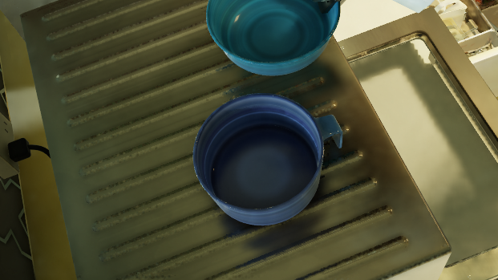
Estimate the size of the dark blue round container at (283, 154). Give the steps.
Actual size ≈ 11.1 cm
Opposite edges: (227, 214), (292, 99)
Apparent size = sqrt((292 - 227)^2 + (214 - 99)^2) = 132 px
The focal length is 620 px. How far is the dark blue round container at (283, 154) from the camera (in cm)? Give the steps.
Distance = focal length * actual size / apparent size = 620 * 11.1 / 132 = 52.1 cm
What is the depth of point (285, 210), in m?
0.494
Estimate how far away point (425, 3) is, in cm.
35.6
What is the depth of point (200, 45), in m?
0.633
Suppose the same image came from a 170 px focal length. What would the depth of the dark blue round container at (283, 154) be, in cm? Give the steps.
Distance = focal length * actual size / apparent size = 170 * 11.1 / 132 = 14.3 cm
